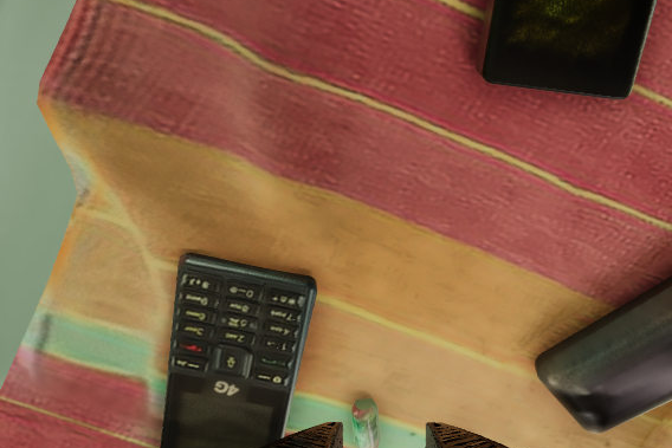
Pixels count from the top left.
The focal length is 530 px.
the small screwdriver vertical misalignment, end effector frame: down by 0.02 m
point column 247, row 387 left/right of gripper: left
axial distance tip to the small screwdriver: 0.04 m
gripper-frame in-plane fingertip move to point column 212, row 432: left by 0.07 m / down by 0.02 m
